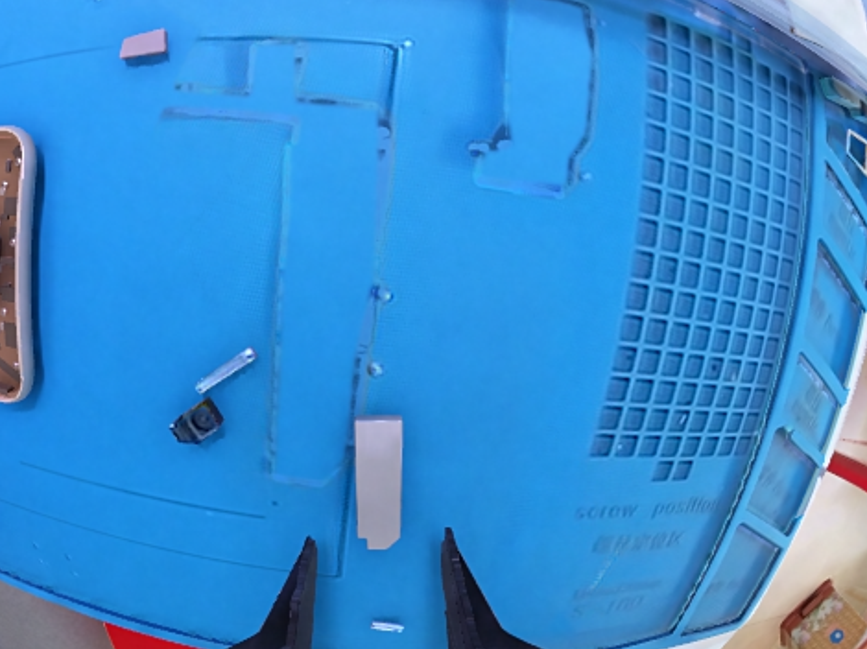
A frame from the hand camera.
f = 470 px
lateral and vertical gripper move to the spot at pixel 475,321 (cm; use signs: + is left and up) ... -2.2, +3.7
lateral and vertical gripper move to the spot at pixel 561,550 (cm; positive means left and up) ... -5.4, -3.0
